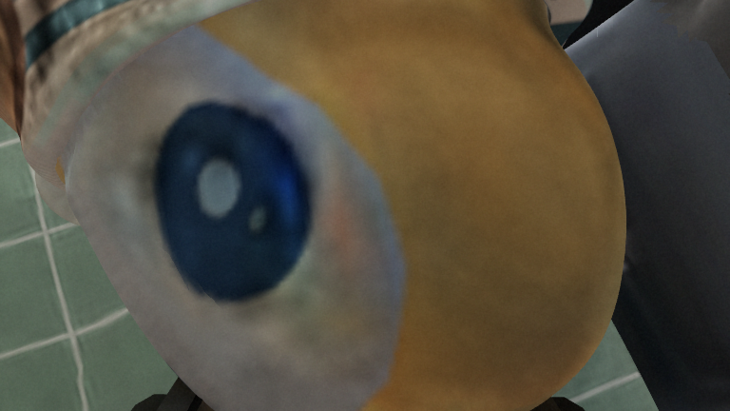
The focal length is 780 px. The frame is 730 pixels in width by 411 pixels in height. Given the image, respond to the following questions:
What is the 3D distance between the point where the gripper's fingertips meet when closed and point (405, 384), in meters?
0.04

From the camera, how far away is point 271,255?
10.3 cm

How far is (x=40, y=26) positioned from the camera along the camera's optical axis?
0.373 feet

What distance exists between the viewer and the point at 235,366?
0.377ft

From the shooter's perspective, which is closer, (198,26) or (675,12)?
(198,26)

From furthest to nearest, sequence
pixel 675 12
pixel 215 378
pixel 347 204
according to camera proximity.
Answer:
pixel 675 12, pixel 215 378, pixel 347 204

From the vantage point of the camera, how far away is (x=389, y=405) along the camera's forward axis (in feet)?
0.36

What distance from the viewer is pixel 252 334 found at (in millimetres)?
110

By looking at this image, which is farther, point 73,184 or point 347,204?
point 73,184

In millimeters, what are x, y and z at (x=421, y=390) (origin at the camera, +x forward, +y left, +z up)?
(108, -8, -26)

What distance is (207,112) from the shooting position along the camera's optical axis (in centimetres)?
10.7

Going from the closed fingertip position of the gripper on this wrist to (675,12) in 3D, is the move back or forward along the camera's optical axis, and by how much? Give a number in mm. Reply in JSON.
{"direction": "forward", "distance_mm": 330}

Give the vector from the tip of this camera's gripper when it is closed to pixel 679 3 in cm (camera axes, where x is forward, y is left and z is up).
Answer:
(32.9, -19.3, 16.5)

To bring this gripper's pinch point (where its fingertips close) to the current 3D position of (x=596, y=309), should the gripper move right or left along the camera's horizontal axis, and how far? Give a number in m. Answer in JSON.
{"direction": "right", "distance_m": 0.035}

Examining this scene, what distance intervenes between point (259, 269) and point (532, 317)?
38 mm

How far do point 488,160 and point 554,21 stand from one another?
50mm

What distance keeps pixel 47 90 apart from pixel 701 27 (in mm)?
420

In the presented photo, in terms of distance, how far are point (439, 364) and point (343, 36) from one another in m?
0.05

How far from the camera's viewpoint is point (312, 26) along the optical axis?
10.3 cm

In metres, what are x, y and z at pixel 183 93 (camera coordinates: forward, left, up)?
(0.107, 0.025, 0.015)

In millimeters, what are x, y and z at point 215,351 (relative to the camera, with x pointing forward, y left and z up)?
(116, 22, -22)

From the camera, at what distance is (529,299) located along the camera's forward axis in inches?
4.15

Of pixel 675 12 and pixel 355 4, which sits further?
pixel 675 12

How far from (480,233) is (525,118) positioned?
1.9cm

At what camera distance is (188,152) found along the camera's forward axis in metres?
0.11

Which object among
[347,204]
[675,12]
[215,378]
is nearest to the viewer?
[347,204]

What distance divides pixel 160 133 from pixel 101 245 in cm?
2.5
